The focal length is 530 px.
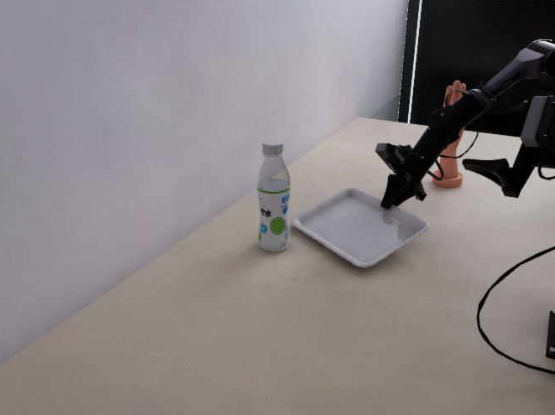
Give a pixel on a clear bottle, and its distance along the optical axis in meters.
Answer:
[279, 197], 1.043 meters

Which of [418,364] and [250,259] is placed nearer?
[418,364]

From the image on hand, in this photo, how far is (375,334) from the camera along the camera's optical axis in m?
0.854

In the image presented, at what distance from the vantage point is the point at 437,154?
116.2 cm

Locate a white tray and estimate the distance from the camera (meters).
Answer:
(376, 238), 1.102 meters

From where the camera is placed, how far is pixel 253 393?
739 millimetres

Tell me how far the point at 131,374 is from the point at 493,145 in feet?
4.469

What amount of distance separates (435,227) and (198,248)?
52.6 centimetres

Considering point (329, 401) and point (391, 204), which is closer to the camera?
point (329, 401)

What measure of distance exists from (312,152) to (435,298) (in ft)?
2.639

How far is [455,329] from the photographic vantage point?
86.4cm

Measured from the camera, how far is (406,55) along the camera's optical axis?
237.8 centimetres

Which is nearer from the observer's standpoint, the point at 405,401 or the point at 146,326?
the point at 405,401

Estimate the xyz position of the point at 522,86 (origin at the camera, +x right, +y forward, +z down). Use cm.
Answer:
(102.9, 223.6, -50.7)

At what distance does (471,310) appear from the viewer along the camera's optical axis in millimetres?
909

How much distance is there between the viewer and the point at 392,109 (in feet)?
7.883

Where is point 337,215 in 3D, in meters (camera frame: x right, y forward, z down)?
(0.137, 1.201, 0.017)

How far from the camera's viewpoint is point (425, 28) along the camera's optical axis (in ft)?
7.642

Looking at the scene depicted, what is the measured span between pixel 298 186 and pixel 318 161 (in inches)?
7.94
